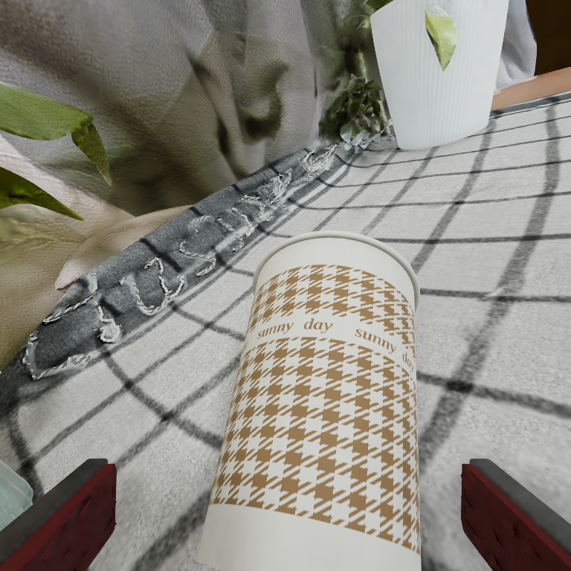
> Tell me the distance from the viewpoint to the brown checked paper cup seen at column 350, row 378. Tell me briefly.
Its depth is about 0.07 meters.
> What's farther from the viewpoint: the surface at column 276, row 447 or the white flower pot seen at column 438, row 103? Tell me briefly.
Looks like the white flower pot seen at column 438, row 103.
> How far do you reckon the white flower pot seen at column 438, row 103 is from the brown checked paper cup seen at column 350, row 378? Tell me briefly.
Roughly 0.39 meters in a straight line.
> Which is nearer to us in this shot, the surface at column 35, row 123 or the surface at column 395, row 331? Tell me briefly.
The surface at column 395, row 331 is closer to the camera.
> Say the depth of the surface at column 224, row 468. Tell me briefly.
That's 0.07 meters.
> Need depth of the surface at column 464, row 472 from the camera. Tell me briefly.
0.07 meters or so.
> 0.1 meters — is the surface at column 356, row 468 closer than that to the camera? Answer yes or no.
Yes
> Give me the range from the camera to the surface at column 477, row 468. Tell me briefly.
It's roughly 0.07 meters from the lens.
